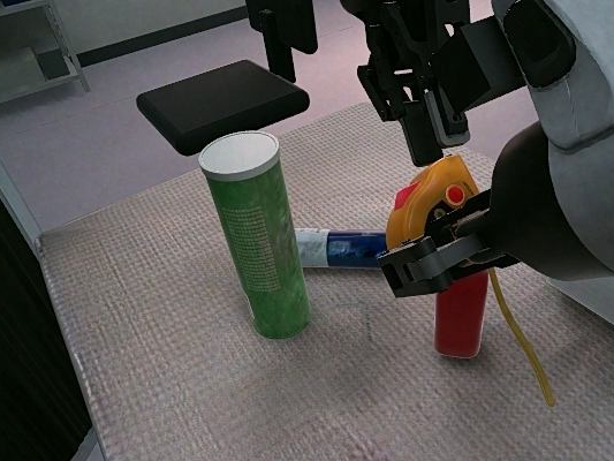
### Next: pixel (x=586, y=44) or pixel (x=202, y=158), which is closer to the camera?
Pixel (x=586, y=44).

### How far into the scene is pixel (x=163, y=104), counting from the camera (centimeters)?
Roughly 167.3 cm.

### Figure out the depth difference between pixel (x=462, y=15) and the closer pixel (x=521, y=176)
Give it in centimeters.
Roughly 10.7 cm.

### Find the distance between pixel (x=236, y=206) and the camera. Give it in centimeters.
Roughly 44.9 cm.

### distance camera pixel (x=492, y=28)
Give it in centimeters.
Roughly 19.5 cm.

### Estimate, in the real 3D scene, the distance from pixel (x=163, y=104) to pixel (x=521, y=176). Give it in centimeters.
Roughly 159.9 cm.

